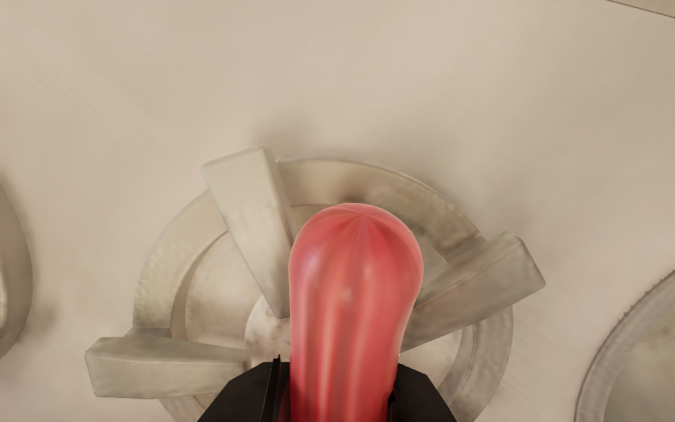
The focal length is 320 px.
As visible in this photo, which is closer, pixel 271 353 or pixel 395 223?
pixel 395 223

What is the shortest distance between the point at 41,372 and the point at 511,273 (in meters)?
0.17

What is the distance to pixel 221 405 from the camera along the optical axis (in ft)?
0.23

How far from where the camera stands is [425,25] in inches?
3.53

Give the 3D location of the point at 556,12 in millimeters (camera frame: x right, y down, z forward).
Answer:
(60, -55, 88)

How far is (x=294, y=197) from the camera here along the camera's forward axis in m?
0.09

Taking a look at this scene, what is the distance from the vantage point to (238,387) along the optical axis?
7.4 cm

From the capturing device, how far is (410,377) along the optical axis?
0.253ft

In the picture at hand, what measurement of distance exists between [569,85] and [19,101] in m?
0.16

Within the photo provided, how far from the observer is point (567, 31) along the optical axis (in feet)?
0.29

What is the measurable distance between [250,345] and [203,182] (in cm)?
5.7

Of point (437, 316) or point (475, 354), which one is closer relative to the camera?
point (437, 316)

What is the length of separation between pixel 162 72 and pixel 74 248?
6.8 cm

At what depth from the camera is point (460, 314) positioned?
0.09 meters

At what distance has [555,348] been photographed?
121 millimetres

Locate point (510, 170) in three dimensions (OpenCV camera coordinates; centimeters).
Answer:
(5.5, -1.3, 10.1)
